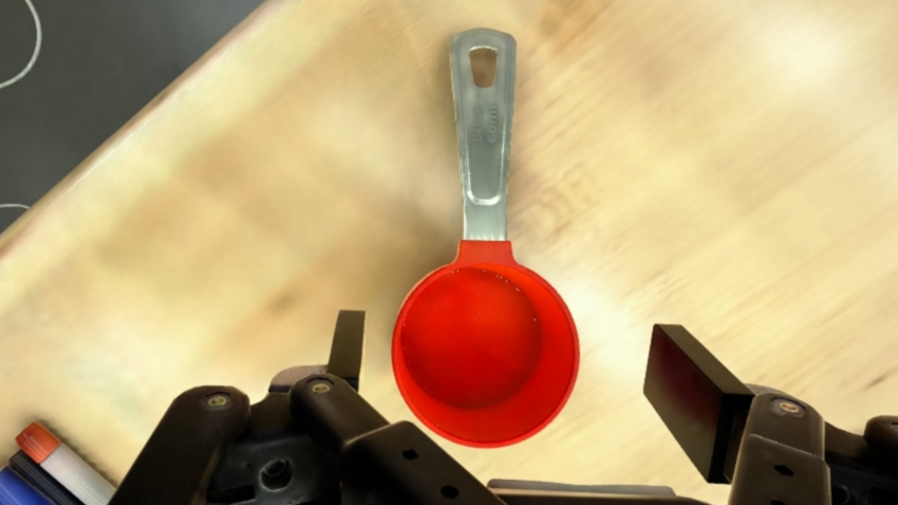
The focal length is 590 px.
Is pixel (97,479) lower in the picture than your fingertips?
yes

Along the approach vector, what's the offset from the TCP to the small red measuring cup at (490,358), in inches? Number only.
0.9

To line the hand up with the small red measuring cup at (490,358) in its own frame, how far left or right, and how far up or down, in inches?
right by 0.1, then down by 0.8

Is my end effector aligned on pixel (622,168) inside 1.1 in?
no

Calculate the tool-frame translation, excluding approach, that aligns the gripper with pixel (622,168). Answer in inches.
right by 1.7, then up by 1.7

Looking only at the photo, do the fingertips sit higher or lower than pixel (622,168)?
lower

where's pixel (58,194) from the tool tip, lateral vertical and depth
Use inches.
left by 5.6, then up by 1.3, then forward by 1.4

